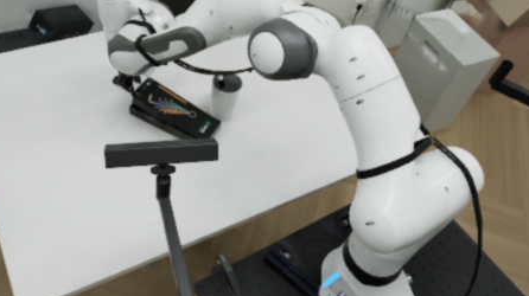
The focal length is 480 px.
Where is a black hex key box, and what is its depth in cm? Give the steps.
Pixel: (190, 116)
Edges: (163, 130), (184, 98)
Span in pixels = sqrt((184 - 163)^2 + (130 - 98)^2) = 38 px
True span: about 10.8 cm
Distance = focal length * true span / span in pixels = 480 * 10.8 / 38 = 136.4 cm
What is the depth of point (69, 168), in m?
1.238
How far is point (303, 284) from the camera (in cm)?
104.1
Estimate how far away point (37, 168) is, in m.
1.226
